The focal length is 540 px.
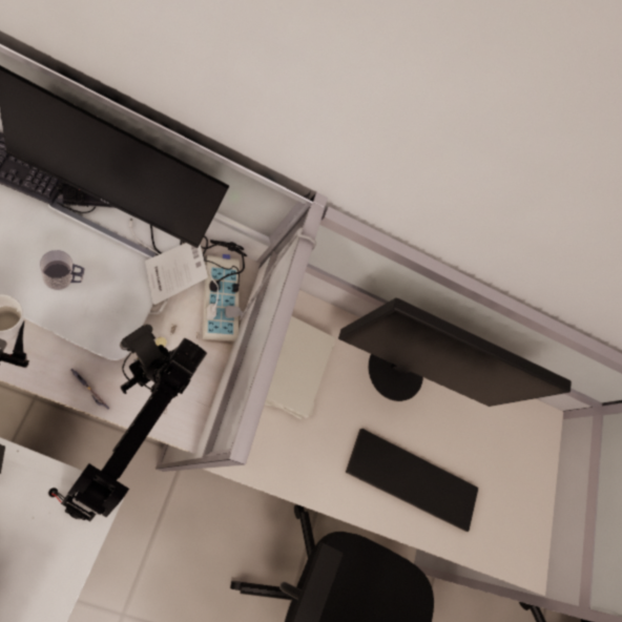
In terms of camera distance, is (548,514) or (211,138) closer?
(211,138)

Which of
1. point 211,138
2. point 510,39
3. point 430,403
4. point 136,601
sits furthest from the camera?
point 136,601

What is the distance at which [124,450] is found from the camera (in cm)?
98.3

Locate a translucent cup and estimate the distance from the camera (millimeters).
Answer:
[60, 271], 1377 millimeters

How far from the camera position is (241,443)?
109.6 cm

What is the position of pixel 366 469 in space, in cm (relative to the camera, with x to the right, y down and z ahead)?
(15.9, 46.6, 163.1)

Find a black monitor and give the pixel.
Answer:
(151,190)

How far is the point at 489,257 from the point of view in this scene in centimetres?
139.4

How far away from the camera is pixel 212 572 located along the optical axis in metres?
2.107

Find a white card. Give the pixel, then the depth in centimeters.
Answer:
[166,282], 150.2 centimeters

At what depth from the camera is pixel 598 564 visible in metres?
1.664

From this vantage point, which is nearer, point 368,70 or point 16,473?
point 368,70

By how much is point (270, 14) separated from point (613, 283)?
1.005 meters

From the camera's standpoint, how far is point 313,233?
4.271 ft

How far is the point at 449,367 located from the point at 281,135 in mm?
783

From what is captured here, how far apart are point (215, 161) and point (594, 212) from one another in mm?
848

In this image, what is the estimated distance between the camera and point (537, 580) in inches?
69.90

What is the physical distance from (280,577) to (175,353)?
1435 millimetres

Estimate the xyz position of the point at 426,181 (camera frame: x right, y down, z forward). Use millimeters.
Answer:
(250, -287, 1200)

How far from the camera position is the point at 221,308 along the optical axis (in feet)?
5.185
